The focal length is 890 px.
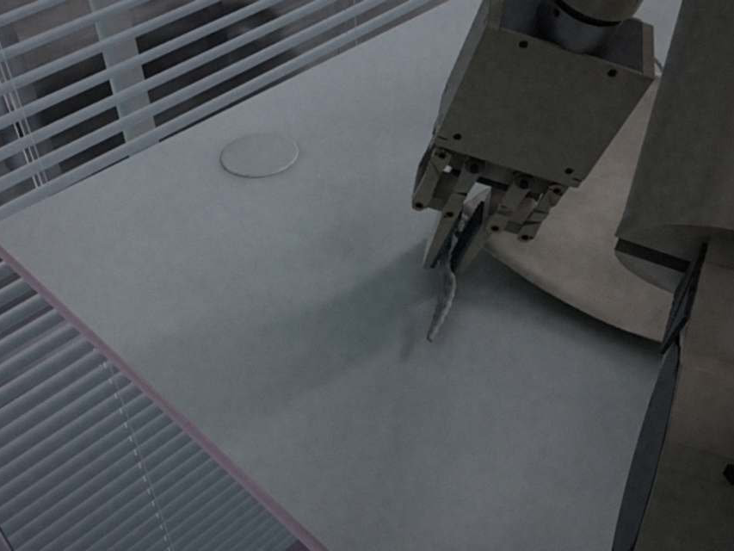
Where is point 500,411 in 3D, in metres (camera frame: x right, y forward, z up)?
(0.074, 0.499, -0.076)

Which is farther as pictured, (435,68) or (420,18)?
(420,18)

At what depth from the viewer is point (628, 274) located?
563 millimetres

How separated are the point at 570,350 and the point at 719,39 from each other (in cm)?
29.2

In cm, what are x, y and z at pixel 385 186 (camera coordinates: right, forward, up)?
(1.4, 66.5, 6.6)

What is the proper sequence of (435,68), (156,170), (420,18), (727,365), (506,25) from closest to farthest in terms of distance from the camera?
(727,365)
(506,25)
(156,170)
(435,68)
(420,18)

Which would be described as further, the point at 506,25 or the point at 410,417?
the point at 410,417

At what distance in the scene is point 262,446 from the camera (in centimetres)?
48.7

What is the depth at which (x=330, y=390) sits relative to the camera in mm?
516

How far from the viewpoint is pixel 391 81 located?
78.2 centimetres

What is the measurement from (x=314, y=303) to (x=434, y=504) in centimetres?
16.7

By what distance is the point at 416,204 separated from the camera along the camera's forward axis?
51.1 centimetres

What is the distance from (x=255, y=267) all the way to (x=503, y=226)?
179mm

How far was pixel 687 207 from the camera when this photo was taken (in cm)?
24.7

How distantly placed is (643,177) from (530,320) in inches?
11.42

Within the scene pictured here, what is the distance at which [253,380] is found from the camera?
1.719 ft

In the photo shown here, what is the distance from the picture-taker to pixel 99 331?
56.0 cm
